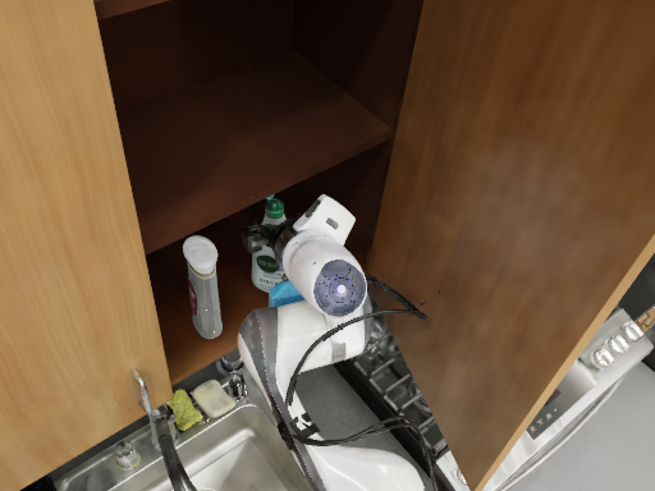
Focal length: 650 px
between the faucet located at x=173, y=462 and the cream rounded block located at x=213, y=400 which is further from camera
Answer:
It's the cream rounded block.
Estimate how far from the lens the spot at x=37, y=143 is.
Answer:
About 61.9 cm from the camera.
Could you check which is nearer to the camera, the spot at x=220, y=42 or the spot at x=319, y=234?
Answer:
Looks like the spot at x=319, y=234.
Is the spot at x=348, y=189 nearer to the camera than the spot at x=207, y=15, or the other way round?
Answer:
Going with the spot at x=207, y=15.
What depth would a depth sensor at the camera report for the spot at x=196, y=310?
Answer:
The spot at x=196, y=310 sits about 111.5 cm away.
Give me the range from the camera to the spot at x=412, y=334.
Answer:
I'd say 113.8 cm.
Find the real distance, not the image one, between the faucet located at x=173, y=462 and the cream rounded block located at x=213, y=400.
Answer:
Roughly 28.9 cm in a straight line.
